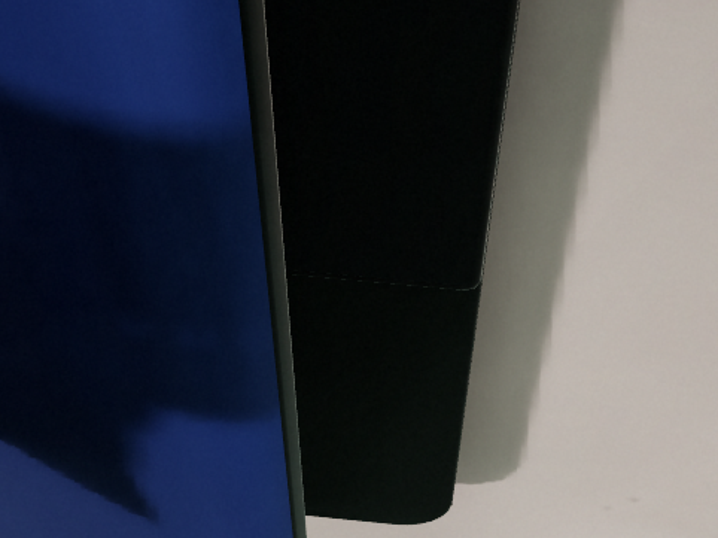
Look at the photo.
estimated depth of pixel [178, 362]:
0.070m.
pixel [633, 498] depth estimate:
0.266m.
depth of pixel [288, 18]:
0.149m.
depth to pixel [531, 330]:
0.220m.
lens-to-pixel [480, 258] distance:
0.181m.
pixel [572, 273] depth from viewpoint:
0.206m.
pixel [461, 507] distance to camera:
0.278m.
